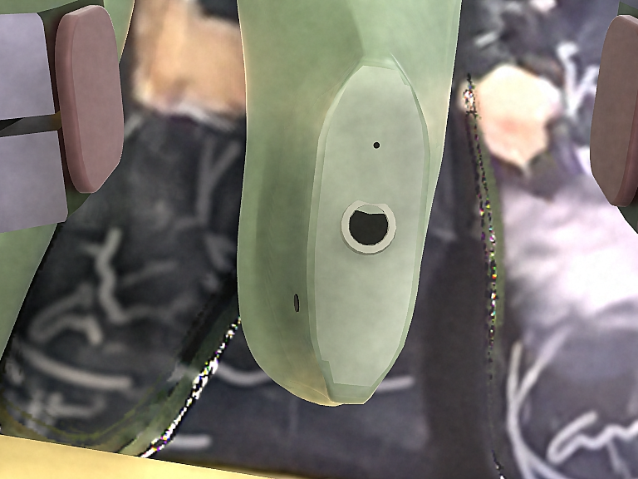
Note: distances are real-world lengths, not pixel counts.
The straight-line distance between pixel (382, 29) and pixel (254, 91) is 0.063 m.
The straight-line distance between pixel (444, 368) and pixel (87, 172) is 0.188 m.
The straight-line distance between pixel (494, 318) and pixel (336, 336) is 0.117 m.
